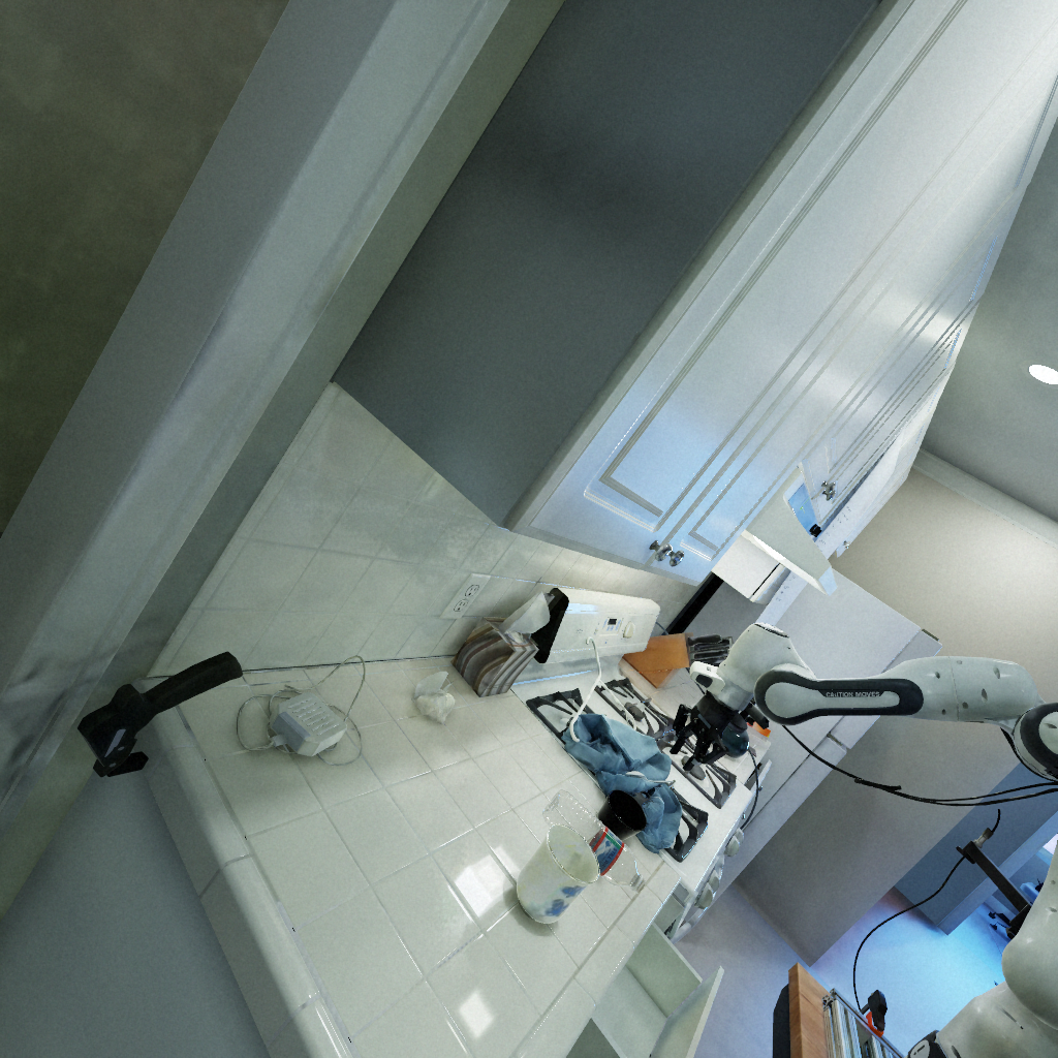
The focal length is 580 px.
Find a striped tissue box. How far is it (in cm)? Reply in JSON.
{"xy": [489, 664], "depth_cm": 121.5}
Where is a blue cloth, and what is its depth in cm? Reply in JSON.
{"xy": [604, 755], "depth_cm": 122.7}
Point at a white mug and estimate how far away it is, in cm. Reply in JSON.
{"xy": [554, 879], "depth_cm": 75.9}
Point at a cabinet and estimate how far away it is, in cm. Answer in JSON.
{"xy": [621, 489], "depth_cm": 61.7}
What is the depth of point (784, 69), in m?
0.455
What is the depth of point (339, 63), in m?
0.493
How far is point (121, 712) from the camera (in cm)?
60.3
